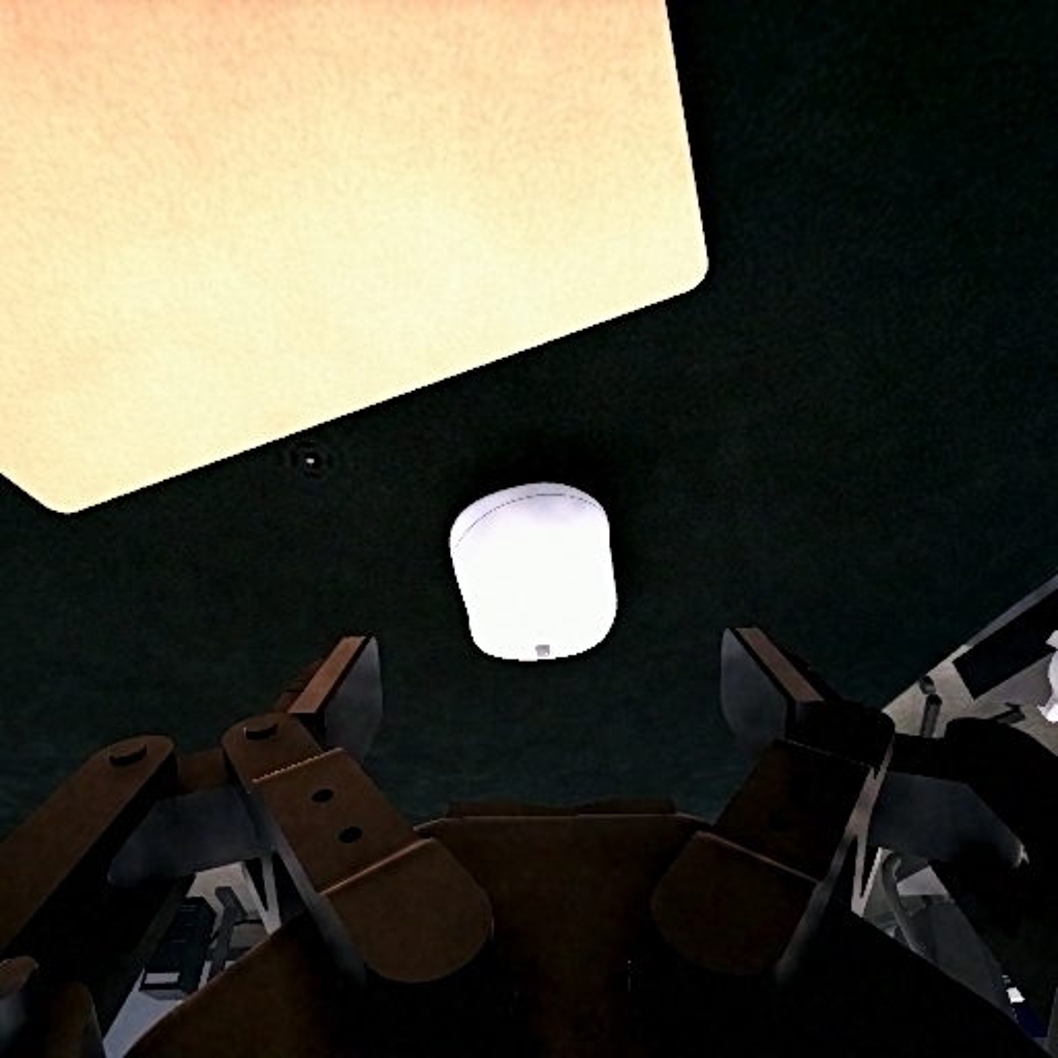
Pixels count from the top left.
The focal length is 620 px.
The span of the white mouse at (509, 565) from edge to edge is 6 centimeters.
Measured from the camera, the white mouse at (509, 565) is 21 centimeters away.
